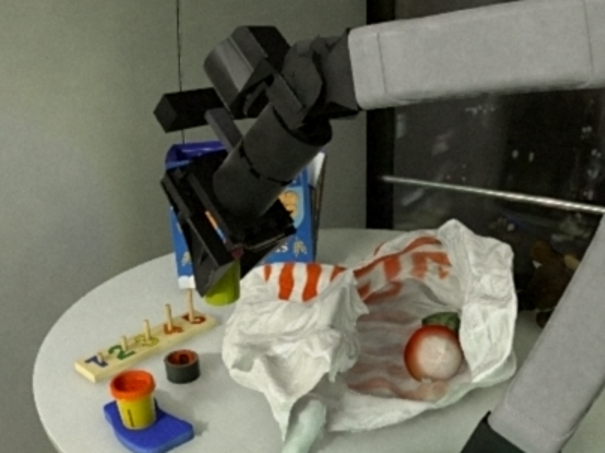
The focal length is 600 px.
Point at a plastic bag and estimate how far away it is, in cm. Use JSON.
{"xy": [305, 344], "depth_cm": 59.0}
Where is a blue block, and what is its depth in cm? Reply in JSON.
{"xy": [170, 431], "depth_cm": 61.4}
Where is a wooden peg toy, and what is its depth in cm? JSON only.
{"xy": [167, 330], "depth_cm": 84.2}
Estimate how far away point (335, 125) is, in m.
2.124
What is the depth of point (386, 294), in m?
0.960
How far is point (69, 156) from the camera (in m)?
1.173
